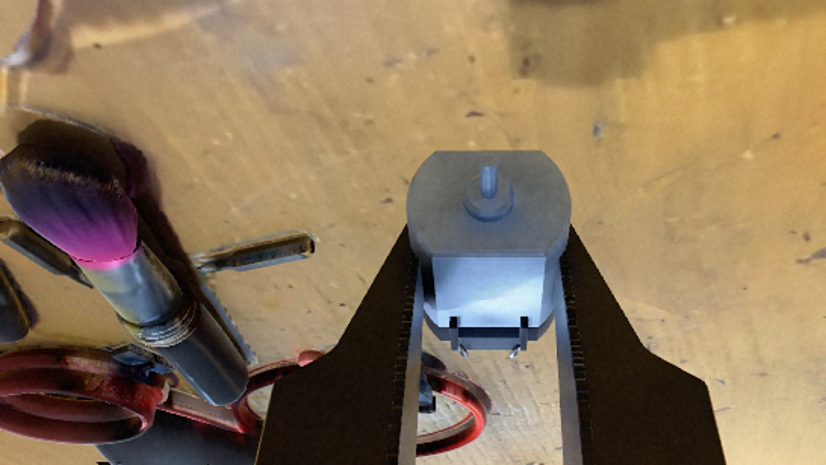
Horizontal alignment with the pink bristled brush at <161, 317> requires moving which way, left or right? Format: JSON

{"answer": "left"}

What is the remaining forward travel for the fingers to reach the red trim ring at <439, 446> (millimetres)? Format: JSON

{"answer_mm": 95}

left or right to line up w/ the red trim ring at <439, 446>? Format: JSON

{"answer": "left"}

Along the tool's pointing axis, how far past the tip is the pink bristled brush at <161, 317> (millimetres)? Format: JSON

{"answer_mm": 46}

